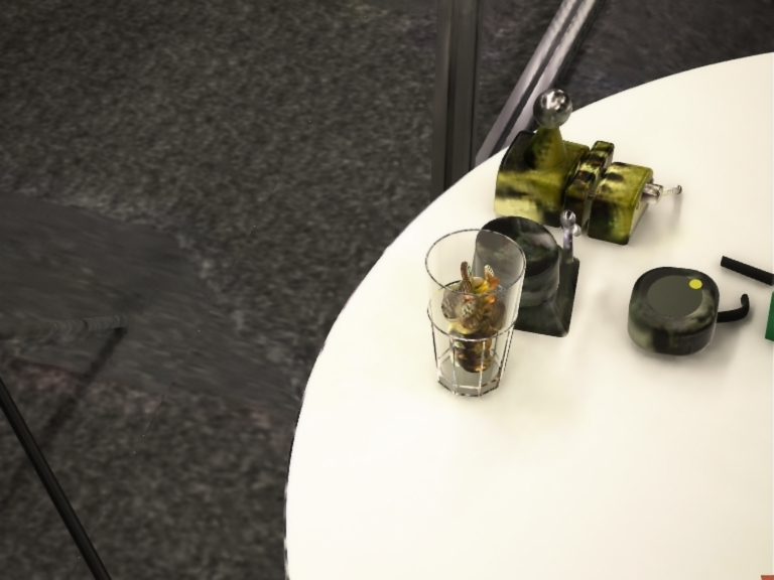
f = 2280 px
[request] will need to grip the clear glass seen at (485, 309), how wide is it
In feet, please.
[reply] 0.2 ft
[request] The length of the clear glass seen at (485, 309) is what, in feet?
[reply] 0.4 ft
